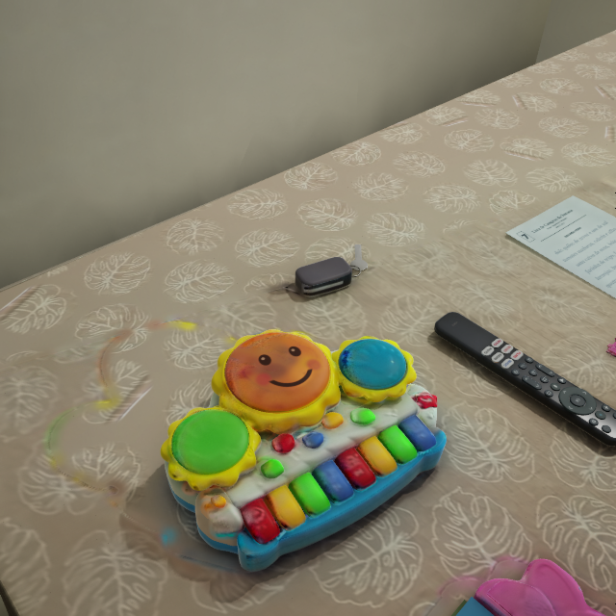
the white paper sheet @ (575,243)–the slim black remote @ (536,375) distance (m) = 0.269
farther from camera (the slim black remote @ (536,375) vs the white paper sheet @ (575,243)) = white paper sheet
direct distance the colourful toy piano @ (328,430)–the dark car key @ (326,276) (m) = 0.238
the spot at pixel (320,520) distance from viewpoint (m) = 0.487
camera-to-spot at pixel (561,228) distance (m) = 0.840
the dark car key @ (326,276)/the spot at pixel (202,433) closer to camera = spot at pixel (202,433)
